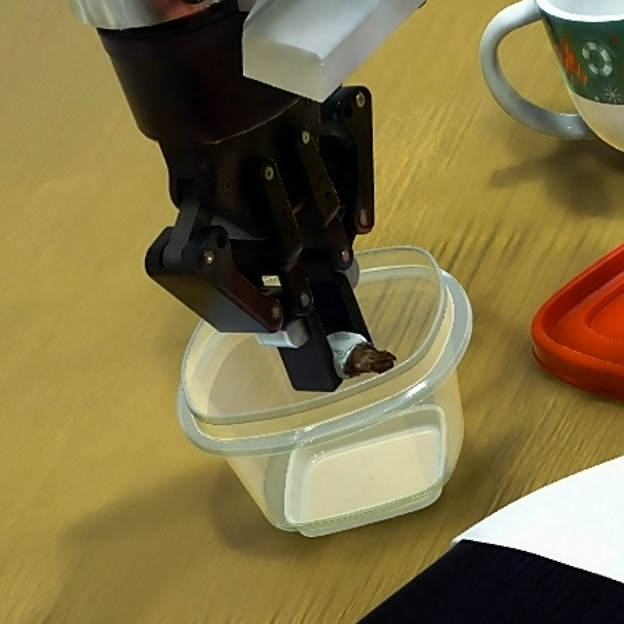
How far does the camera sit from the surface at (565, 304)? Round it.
169 cm

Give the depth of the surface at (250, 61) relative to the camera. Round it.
146 cm

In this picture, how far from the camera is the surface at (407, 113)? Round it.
192 cm

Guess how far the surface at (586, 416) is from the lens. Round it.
163 cm

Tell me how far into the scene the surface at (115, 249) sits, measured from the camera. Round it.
190 cm

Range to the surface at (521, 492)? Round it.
160 cm

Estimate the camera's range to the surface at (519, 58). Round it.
193 cm

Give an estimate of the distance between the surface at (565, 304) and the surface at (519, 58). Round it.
27 cm

